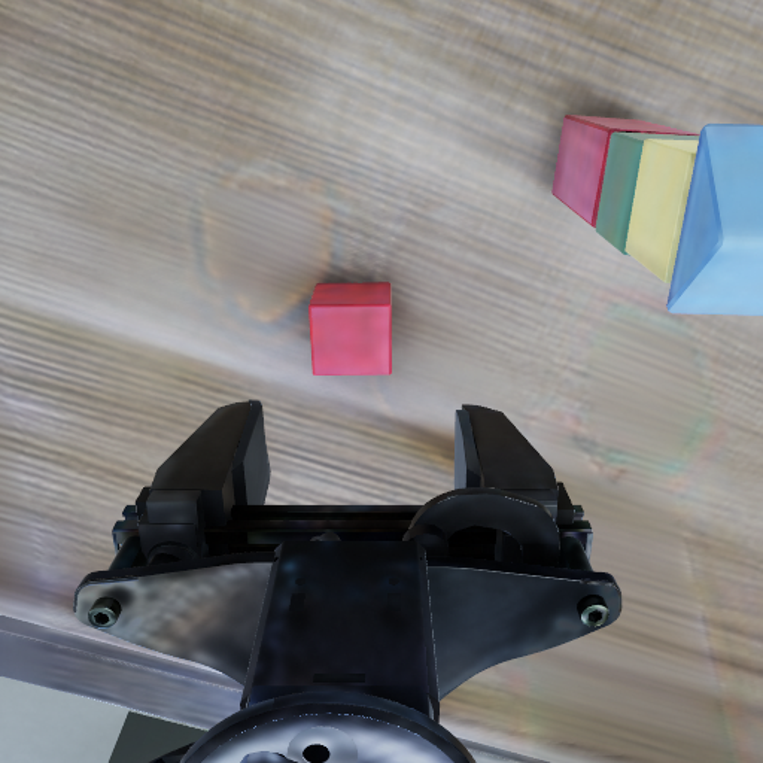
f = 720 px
The red cube has a width of 30 mm.
Looking at the red block at pixel 575,152 and the green block at pixel 619,213, the camera sits closer to the green block.
Comparing how far the yellow block at pixel 654,182 and the red cube are from the camera, the nearer is the yellow block.
